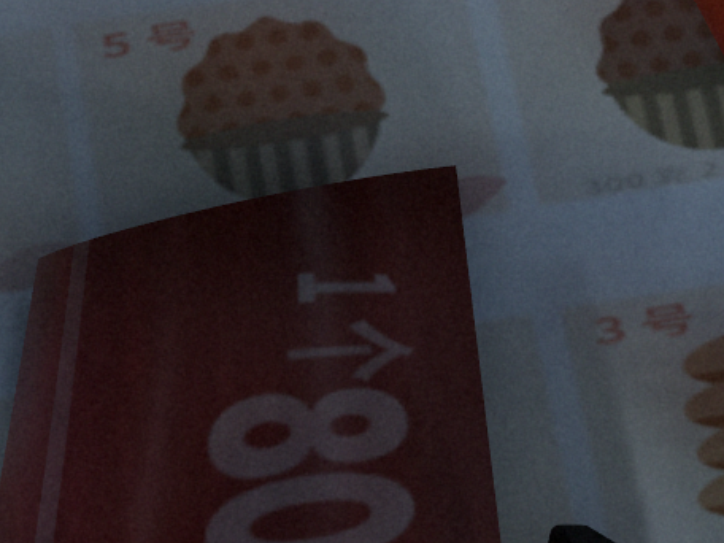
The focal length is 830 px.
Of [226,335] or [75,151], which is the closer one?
[226,335]

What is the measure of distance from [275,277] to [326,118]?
5.9 cm

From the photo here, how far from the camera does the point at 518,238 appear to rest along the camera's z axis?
165 mm

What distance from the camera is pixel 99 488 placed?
11.0 cm

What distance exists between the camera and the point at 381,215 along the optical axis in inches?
4.98

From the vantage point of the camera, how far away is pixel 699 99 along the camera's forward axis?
17.4 cm

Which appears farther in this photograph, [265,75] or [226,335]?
[265,75]

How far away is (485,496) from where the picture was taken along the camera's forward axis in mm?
121

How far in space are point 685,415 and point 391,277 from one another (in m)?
0.072

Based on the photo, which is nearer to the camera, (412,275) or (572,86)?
(412,275)

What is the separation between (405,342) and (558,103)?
73 mm

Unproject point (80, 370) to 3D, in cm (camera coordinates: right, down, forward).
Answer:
(-4.2, 1.5, 12.0)

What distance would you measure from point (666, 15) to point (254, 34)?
0.082 m

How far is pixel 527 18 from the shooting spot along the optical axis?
0.174 meters

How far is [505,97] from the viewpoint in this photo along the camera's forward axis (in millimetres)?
170

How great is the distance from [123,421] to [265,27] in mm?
91

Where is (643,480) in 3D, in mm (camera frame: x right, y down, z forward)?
(52, 39, 157)

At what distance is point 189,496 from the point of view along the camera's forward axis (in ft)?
0.347

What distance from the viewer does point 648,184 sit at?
0.555 ft

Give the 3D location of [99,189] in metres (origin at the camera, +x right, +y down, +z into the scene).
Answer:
(-0.051, -0.016, 0.160)
